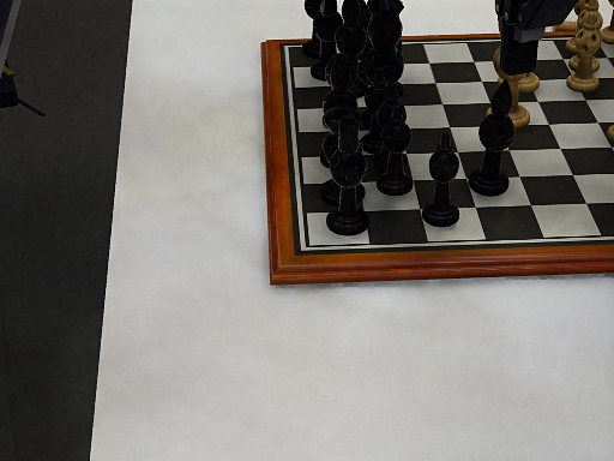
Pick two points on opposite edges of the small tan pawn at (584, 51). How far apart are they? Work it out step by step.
Actual size ≈ 5.9 cm
Endpoints: (582, 92), (586, 21)
Size in pixels = √((586 - 582)² + (92 - 21)²) = 71 px
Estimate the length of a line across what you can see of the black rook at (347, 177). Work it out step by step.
Actual size ≈ 8.3 cm
Endpoints: (347, 117), (347, 236)
Size in pixels = 236 - 117 = 119 px
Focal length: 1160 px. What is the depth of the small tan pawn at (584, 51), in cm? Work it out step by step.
Distance from the camera = focal length · actual size / size in pixels = 1160 · 5.9 / 71 = 96.4 cm
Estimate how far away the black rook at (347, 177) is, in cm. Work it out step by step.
Distance from the camera = focal length · actual size / size in pixels = 1160 · 8.3 / 119 = 80.9 cm
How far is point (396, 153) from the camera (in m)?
0.82
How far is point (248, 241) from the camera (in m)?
0.81
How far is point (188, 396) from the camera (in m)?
0.68
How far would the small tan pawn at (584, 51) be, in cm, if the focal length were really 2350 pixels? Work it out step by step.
Distance from the camera = focal length · actual size / size in pixels = 2350 · 5.9 / 71 = 195.3 cm
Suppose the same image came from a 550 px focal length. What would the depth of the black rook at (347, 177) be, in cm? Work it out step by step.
Distance from the camera = focal length · actual size / size in pixels = 550 · 8.3 / 119 = 38.4 cm
